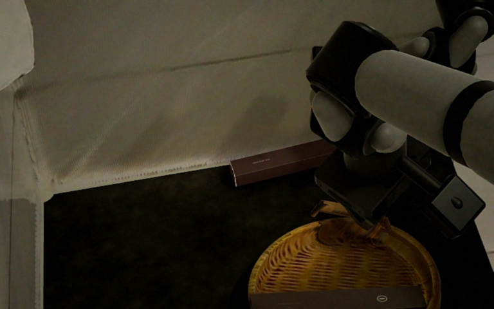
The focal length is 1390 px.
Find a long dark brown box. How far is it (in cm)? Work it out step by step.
Location: (305, 158)
Edge pixels: (280, 148), (286, 174)
Apparent span = √((286 - 280)² + (174 - 148)²) = 27 px
Physical span ≈ 3.5 cm
Distance = focal length · physical span / apparent span = 1390 · 3.5 / 27 = 180.2 cm
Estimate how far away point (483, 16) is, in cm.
151.6
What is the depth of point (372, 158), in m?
1.216
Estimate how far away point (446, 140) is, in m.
0.987
